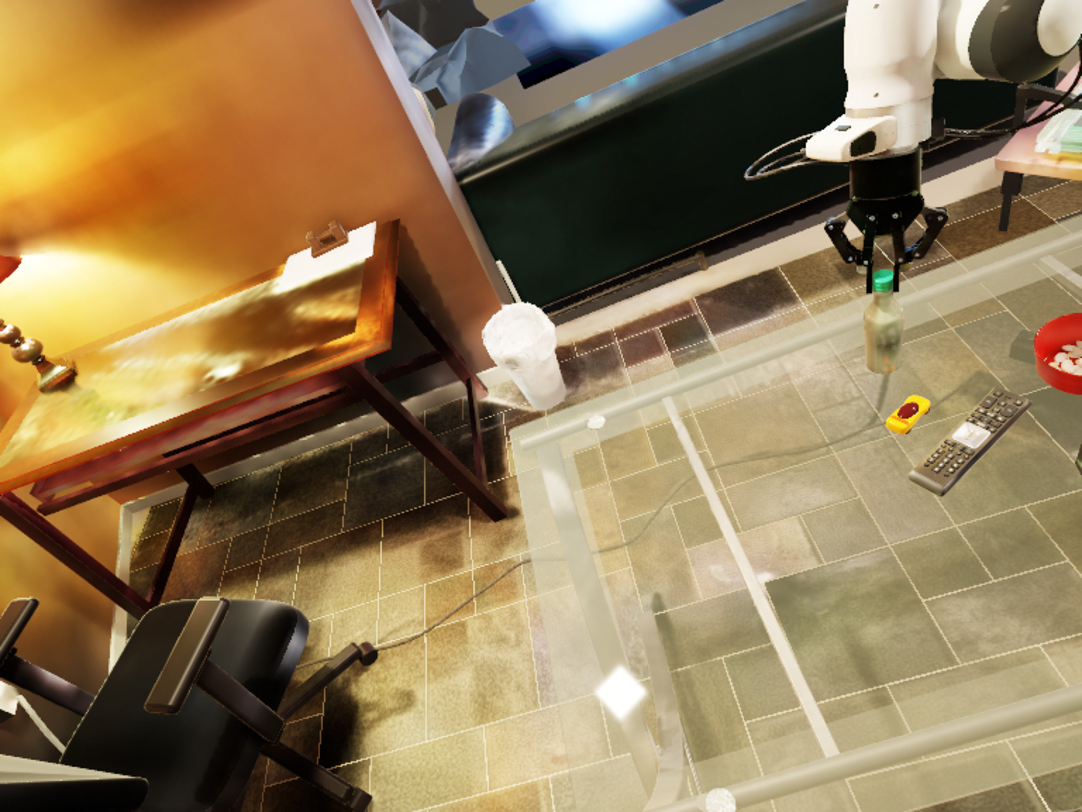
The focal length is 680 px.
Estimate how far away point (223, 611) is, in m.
1.293
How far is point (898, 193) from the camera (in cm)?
78.1
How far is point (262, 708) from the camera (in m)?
1.396
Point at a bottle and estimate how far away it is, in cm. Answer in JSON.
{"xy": [882, 334], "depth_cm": 90.6}
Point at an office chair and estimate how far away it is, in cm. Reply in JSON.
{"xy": [189, 718], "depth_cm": 146.5}
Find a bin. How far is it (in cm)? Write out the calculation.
Pixel: (529, 336)
Endpoints: (498, 311), (565, 394)
Span in pixels = √((565 − 498)² + (394 − 311)²) = 107 px
Actual span ≈ 36.0 cm
Depth = focal length × actual span / span in pixels = 680 × 36.0 / 107 = 228.8 cm
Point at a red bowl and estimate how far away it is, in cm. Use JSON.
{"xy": [1051, 347], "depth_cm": 95.4}
